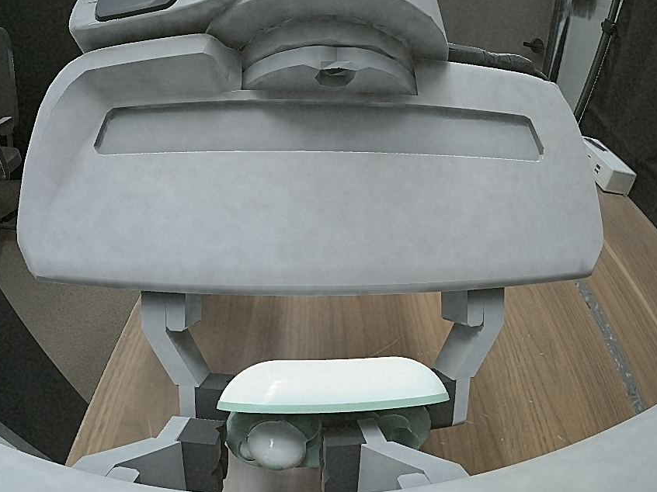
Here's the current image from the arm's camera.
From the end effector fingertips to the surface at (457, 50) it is 5.7 inches.
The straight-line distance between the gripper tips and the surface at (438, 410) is 2.0 inches.
